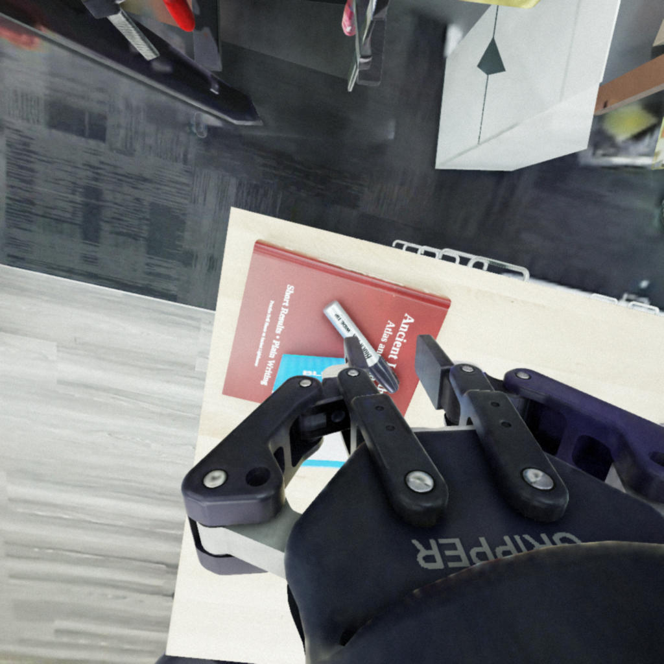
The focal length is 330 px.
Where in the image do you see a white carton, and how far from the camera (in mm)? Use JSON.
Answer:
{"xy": [510, 56], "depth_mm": 765}

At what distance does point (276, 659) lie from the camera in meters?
0.633

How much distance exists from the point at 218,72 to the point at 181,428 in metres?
1.375

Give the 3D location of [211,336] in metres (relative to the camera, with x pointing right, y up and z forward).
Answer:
(-0.496, -0.020, 1.339)

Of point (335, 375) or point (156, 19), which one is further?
point (156, 19)

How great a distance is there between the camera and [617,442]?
3.56 inches

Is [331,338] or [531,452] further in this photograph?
[331,338]

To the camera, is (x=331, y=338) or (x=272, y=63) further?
(x=272, y=63)

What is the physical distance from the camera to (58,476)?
1503 mm

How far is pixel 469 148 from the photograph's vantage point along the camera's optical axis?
94.8cm

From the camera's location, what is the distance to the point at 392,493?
7.0 cm

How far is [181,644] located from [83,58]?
1.609 metres

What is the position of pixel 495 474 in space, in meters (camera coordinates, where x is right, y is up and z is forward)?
(0.039, -0.034, 0.078)

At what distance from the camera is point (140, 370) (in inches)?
53.86

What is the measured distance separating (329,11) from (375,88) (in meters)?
0.259

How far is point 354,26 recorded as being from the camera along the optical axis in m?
0.466

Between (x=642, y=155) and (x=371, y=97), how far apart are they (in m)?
1.033

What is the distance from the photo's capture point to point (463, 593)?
0.120 feet
